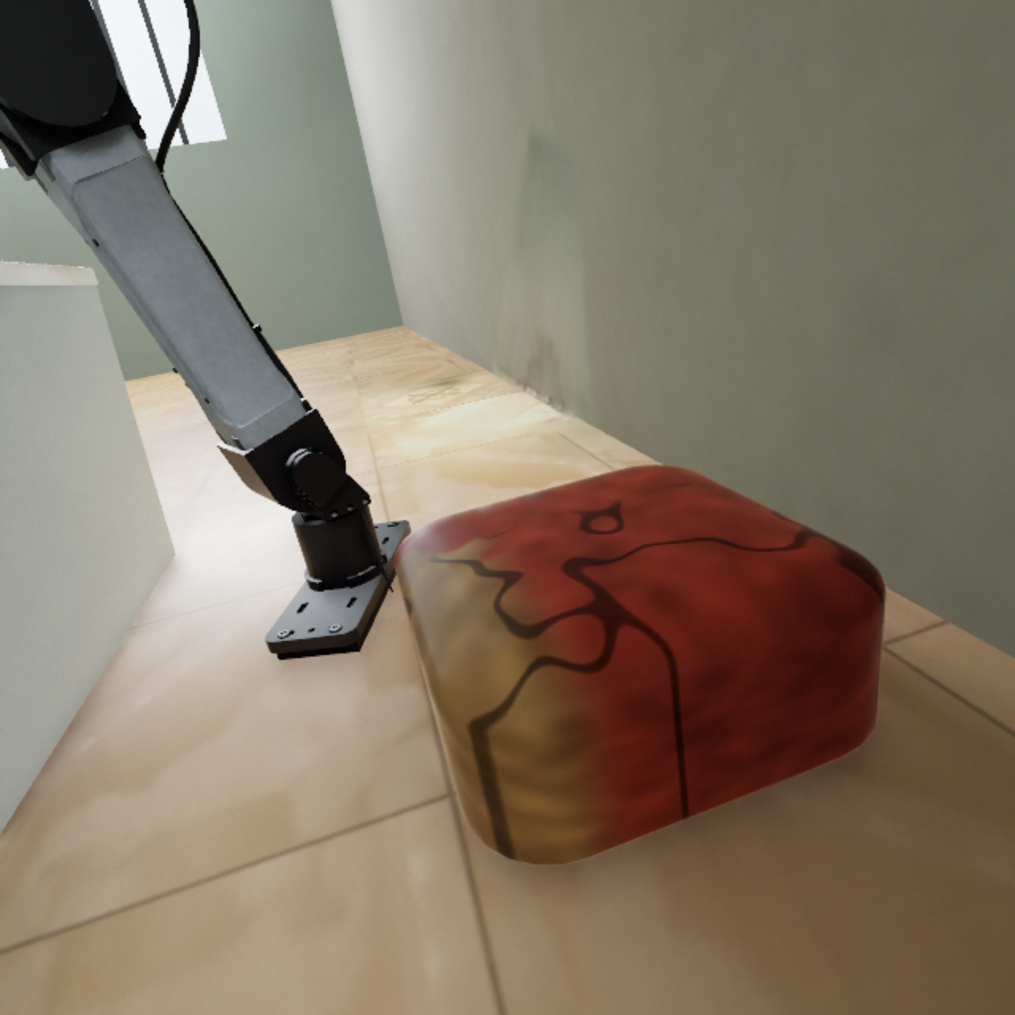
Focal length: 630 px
need width of the red rounded block
Measure in cm. Just the number.
19.8
